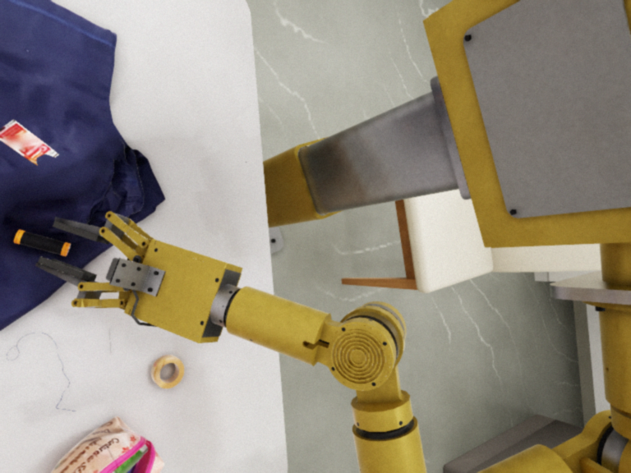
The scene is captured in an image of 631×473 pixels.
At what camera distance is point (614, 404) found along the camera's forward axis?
49.0 centimetres

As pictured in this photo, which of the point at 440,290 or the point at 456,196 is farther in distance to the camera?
the point at 440,290

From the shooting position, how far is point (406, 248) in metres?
1.49

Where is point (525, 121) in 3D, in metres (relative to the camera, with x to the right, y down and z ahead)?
(0.233, -0.128, 0.465)

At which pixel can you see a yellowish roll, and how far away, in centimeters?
(171, 358), 61.3 centimeters

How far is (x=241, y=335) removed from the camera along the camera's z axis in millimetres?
401

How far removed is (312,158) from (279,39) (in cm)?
112.0

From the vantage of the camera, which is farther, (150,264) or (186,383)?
(186,383)

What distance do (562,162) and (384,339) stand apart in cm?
27.9

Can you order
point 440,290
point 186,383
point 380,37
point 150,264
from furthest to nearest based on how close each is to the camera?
point 440,290, point 380,37, point 186,383, point 150,264

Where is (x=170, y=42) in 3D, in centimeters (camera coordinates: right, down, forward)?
(-22.9, -30.7, 66.1)

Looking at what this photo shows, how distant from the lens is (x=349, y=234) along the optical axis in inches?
73.36

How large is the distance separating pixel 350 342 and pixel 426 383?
6.195ft

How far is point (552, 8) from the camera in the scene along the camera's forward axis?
1.340 feet

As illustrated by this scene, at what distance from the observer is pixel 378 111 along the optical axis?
2005 millimetres

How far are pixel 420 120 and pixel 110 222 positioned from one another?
426mm

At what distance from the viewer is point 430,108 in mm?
575

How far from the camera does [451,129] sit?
545mm

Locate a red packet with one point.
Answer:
[35,146]
